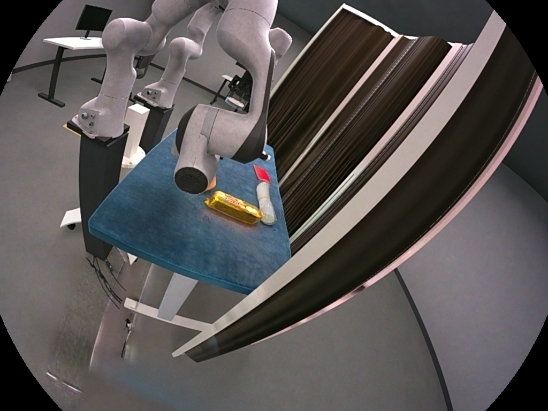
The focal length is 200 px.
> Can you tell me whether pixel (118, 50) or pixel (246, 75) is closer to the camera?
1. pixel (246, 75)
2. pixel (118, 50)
2. pixel (118, 50)
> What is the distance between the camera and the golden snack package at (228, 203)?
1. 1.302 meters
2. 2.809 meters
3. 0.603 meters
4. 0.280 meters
3. 0.603 meters
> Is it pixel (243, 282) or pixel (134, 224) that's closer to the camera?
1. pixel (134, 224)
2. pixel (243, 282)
1. pixel (134, 224)
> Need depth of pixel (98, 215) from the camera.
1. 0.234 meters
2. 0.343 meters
2. 0.343 meters
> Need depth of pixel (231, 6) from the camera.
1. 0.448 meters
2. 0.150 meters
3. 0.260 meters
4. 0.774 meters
3. 0.260 meters
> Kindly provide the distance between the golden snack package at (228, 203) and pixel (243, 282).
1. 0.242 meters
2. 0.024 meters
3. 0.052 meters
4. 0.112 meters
1. 0.242 meters
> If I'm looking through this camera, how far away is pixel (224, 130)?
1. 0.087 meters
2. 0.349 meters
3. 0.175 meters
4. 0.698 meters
2. 0.349 meters
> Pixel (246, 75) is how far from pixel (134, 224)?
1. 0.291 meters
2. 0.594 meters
2. 0.594 meters
